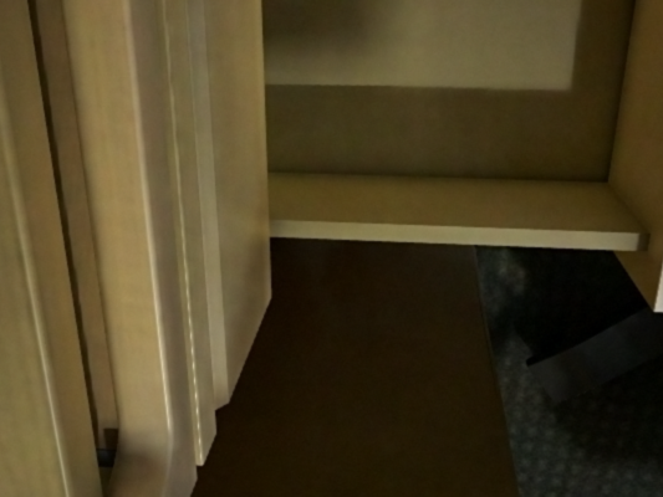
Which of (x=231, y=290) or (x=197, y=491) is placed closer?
(x=231, y=290)

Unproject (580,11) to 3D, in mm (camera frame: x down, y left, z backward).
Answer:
(-151, -159, -464)

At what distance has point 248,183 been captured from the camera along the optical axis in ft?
1.13

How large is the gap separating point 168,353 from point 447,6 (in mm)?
329

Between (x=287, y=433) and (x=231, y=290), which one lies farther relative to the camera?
(x=287, y=433)

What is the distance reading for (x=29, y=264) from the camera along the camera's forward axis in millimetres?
185

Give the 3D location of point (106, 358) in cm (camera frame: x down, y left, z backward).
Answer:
(3.6, 7.4, -23.8)

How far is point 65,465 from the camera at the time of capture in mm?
209

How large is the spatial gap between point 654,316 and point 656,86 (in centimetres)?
53.1

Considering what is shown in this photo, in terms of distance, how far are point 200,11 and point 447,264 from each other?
520 mm

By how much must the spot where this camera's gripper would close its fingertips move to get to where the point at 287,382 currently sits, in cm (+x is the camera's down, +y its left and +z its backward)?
(8.1, 3.3, -43.7)

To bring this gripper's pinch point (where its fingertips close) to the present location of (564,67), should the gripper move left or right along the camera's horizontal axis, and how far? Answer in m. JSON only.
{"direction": "right", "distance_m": 0.152}

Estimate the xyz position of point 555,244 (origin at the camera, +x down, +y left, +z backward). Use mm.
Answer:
(-3, -130, -421)

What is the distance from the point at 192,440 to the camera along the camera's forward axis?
26.6 centimetres

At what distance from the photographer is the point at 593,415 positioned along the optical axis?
102.1 cm

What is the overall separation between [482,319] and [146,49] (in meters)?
0.48

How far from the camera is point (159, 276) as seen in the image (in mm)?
224

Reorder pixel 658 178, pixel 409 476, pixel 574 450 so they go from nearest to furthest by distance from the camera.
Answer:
pixel 658 178, pixel 409 476, pixel 574 450

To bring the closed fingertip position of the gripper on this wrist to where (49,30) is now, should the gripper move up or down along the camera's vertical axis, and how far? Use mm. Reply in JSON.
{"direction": "up", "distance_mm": 75}

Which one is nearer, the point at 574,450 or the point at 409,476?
the point at 409,476

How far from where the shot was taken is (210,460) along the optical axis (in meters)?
0.44

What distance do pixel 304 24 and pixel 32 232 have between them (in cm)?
33.8

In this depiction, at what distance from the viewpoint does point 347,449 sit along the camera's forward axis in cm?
46.0

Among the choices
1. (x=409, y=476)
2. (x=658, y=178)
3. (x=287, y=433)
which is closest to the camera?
(x=658, y=178)

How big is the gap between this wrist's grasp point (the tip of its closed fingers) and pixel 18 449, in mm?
155

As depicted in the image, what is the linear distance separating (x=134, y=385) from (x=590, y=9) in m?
0.38

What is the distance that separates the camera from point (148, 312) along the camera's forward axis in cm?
22.6
